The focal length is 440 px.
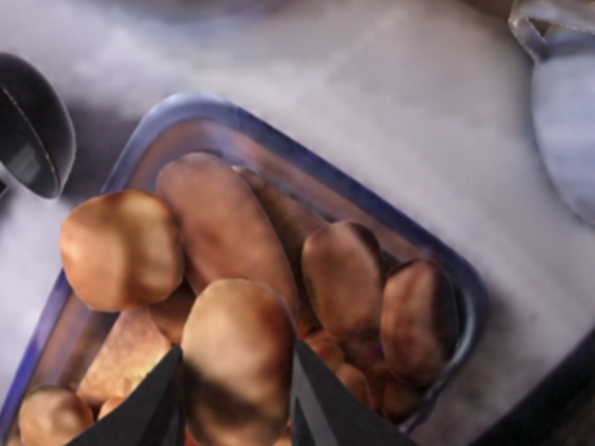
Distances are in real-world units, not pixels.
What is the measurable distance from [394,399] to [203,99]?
15.9 cm

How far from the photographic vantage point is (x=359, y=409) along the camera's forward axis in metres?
0.07

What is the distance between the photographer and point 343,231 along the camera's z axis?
0.18 m

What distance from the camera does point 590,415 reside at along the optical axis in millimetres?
244

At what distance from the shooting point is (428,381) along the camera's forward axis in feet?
0.63

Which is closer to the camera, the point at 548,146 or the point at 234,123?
the point at 234,123

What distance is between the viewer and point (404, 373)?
0.19m

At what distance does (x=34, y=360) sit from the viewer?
16.7cm

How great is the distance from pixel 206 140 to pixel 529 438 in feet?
0.91

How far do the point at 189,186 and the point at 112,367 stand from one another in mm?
98

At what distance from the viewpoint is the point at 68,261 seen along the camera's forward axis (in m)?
0.14

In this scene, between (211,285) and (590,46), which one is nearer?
(211,285)

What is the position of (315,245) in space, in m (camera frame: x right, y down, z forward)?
(0.007, 0.009, 0.182)

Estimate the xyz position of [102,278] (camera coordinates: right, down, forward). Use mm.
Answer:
(-68, 19, 143)

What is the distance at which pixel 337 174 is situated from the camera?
0.17 metres

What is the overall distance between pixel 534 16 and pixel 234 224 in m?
0.16

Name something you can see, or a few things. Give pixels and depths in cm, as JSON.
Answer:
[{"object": "black ladle", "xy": [40, 160], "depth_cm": 18.2}]
